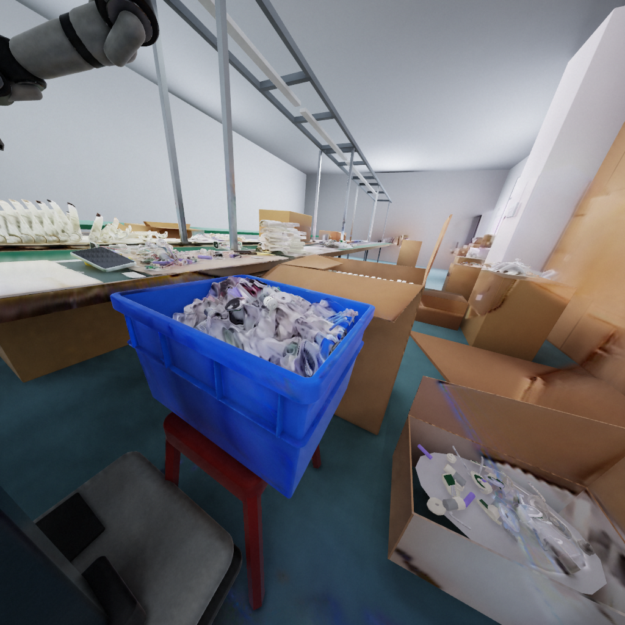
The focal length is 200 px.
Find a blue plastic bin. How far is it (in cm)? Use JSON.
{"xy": [230, 399], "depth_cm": 35.2}
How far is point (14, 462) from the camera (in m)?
0.747
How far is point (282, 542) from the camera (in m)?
0.618
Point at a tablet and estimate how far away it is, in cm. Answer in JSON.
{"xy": [102, 259], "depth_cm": 54.7}
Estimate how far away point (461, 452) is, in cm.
74.2
